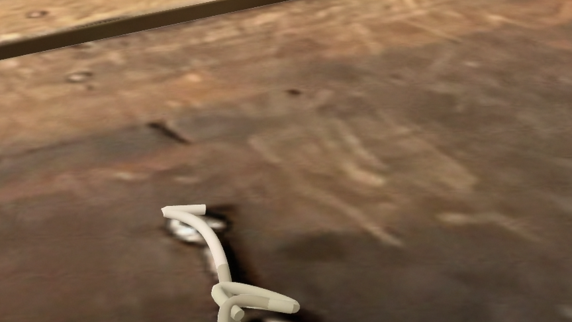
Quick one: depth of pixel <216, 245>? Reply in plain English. The camera sees pixel <216, 245> at a depth of 9.8 in.
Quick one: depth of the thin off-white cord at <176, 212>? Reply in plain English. The camera sees the thin off-white cord at <176, 212> at a depth of 10.2 in.
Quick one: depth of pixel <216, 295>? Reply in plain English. The camera sees pixel <216, 295> at a depth of 9.0 in.
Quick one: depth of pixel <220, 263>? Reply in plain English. The camera sees pixel <220, 263> at a depth of 9.6 in.
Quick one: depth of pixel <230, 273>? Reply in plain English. The camera sees pixel <230, 273> at a depth of 9.5 in.
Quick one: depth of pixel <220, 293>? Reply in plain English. The camera sees pixel <220, 293> at a depth of 9.0 in.
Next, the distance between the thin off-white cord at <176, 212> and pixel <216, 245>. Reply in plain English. distance from the thin off-white cord at <176, 212> to pixel <216, 245> is roughly 0.7 in
